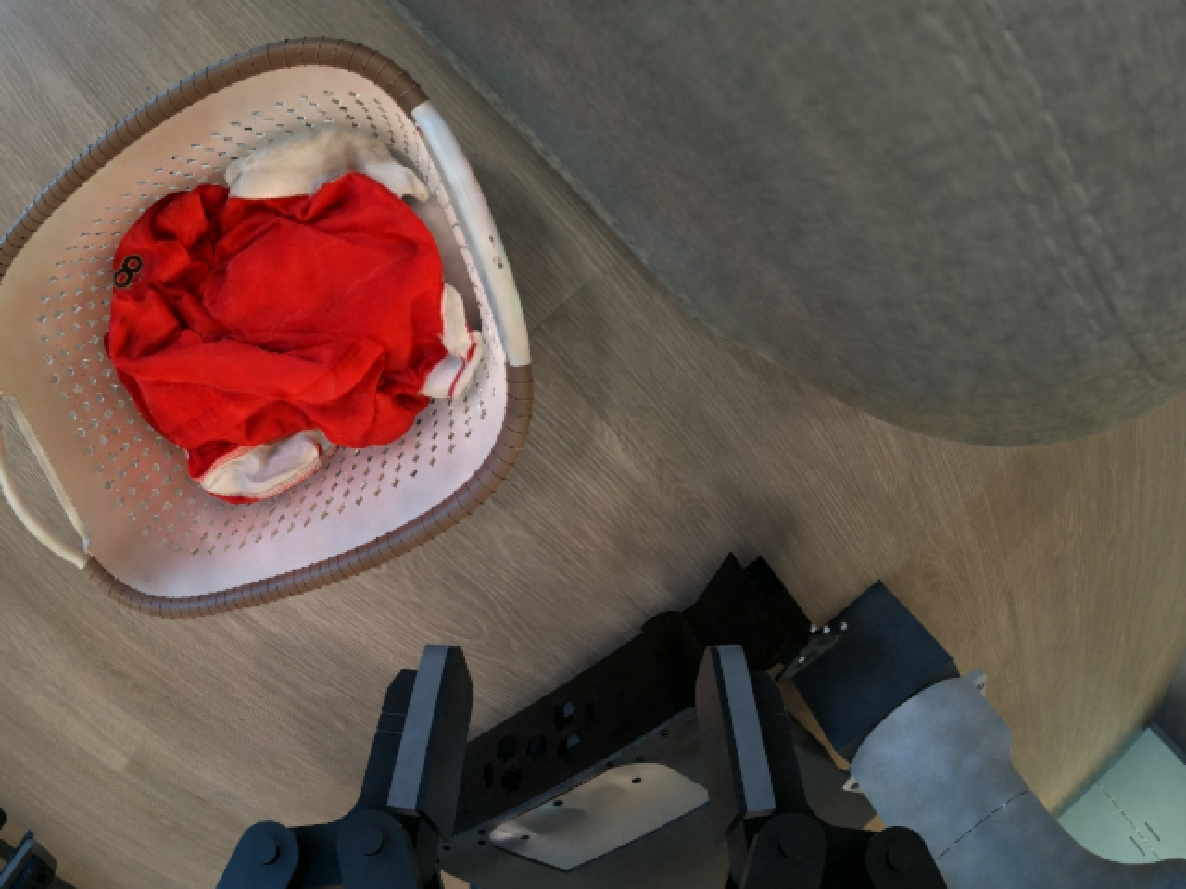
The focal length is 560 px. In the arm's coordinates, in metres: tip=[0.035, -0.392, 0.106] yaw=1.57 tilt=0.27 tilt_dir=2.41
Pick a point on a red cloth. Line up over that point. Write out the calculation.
Red cloth: pixel (208, 338)
Spot straight below the gripper: (527, 431)
Offset right in the image ≈ -0.181 m
Offset up in the image ≈ 0.040 m
Image right, in the arm's axes = (cos(yaw), sin(yaw)) = (cos(1.57), sin(1.57)) = (0.001, 1.000)
Image up, in the arm's axes = (-sin(yaw), cos(yaw)) = (-1.000, 0.001)
Move = offset right × image right + offset up × image up = -0.181 × (0.001, 1.000) + 0.040 × (-1.000, 0.001) = (-0.040, -0.181) m
New position = tip + move = (0.035, -0.392) + (-0.040, -0.181) = (-0.005, -0.573) m
Length of the move = √((-0.040)² + (-0.181)²) = 0.185 m
Lined up before moving (within 0.02 m)? 0.185 ≥ 0.02, so no
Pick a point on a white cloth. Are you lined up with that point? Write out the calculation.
White cloth: pixel (264, 167)
Spot straight below the gripper: (527, 431)
Offset right in the image ≈ -0.137 m
Offset up in the image ≈ 0.131 m
Image right, in the arm's axes = (cos(yaw), sin(yaw)) = (cos(1.57), sin(1.57)) = (0.001, 1.000)
Image up, in the arm's axes = (-sin(yaw), cos(yaw)) = (-1.000, 0.001)
Move = offset right × image right + offset up × image up = -0.137 × (0.001, 1.000) + 0.131 × (-1.000, 0.001) = (-0.131, -0.137) m
New position = tip + move = (0.035, -0.392) + (-0.131, -0.137) = (-0.096, -0.529) m
Length of the move = √((-0.131)² + (-0.137)²) = 0.190 m
Lined up (within 0.02 m)? 0.190 ≥ 0.02, so no
